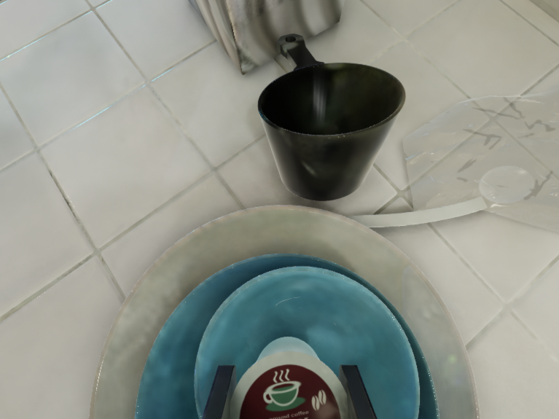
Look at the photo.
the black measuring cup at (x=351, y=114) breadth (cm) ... 8
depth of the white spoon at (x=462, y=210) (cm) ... 16
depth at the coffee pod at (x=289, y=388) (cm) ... 9
